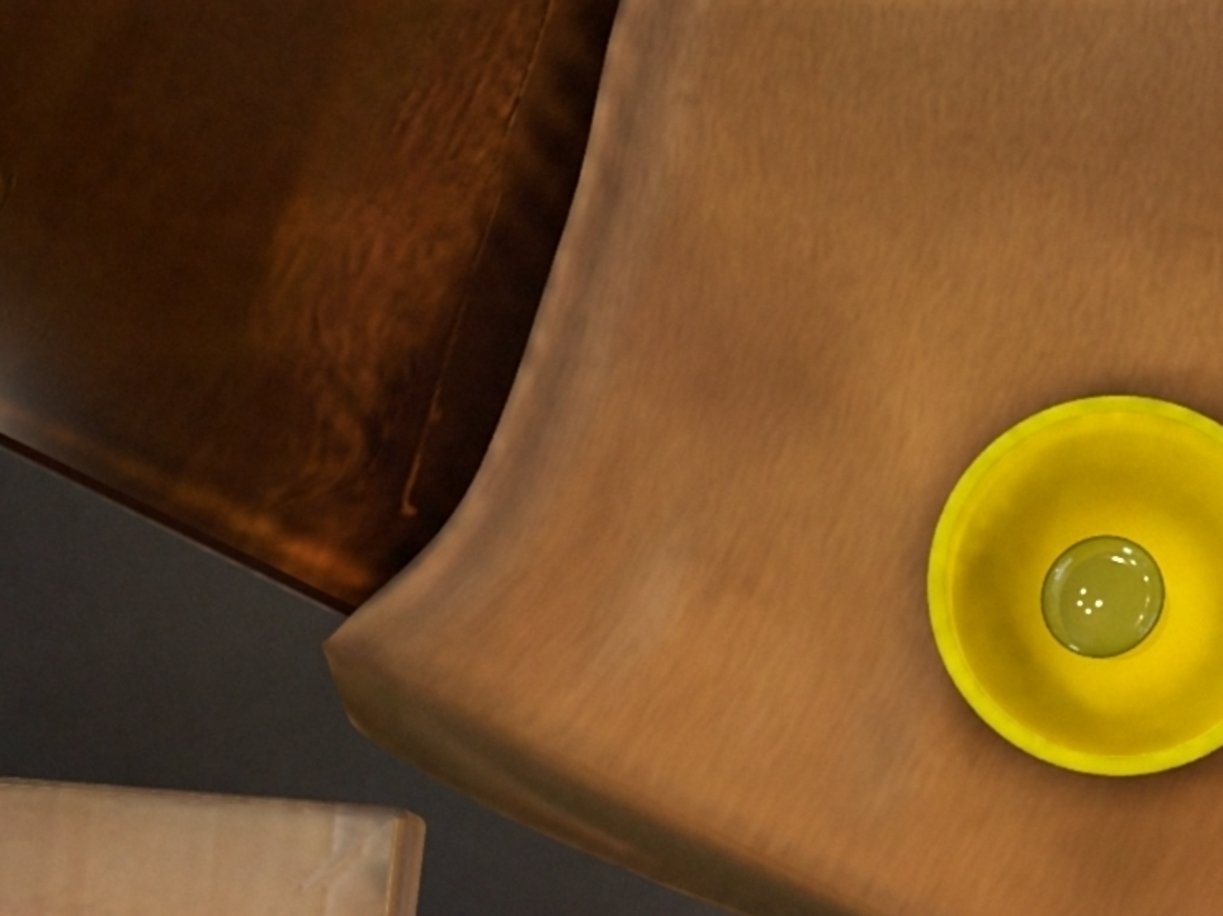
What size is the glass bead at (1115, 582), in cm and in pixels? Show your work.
Physical span ≈ 2.1 cm
Endpoints: (1058, 641), (1147, 551)
Apparent span = √((1147 − 1058)² + (641 − 551)²) = 127 px
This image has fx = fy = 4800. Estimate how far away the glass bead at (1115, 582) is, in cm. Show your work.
Depth = focal length × physical span / apparent span = 4800 × 2.1 / 127 = 79.4 cm
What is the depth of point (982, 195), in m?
0.789
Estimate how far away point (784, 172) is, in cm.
78.9
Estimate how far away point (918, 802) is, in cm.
77.6
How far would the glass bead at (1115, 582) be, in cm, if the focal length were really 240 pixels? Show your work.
Depth = focal length × physical span / apparent span = 240 × 2.1 / 127 = 4.0 cm
